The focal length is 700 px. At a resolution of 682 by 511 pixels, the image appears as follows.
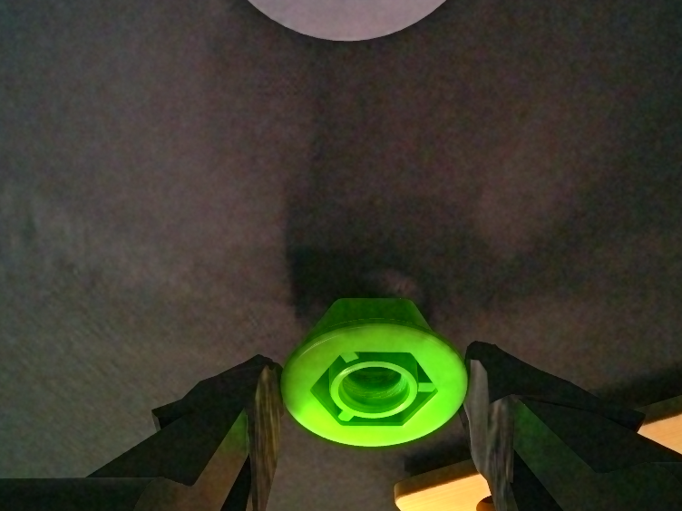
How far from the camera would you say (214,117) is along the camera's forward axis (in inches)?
4.63

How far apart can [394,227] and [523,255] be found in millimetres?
26

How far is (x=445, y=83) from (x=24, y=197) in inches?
3.08

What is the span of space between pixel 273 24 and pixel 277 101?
13 millimetres

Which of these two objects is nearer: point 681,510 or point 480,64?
point 681,510

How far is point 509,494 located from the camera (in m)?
0.112

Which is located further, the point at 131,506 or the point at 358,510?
the point at 358,510

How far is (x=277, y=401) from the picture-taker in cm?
12.9

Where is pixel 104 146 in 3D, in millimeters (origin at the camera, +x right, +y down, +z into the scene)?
(-41, -19, 121)

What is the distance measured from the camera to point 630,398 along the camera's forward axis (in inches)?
6.37

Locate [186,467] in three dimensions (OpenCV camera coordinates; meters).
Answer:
(-0.019, 0.026, 0.086)

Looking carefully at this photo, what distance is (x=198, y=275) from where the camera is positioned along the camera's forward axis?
139mm

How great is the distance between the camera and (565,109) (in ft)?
0.383

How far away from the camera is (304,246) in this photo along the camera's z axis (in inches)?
5.30

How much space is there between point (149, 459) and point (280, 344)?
64 mm

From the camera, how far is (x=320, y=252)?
0.444 feet

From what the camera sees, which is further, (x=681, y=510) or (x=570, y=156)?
(x=570, y=156)

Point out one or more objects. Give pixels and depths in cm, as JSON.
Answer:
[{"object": "green nut", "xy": [360, 373], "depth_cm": 13.8}]
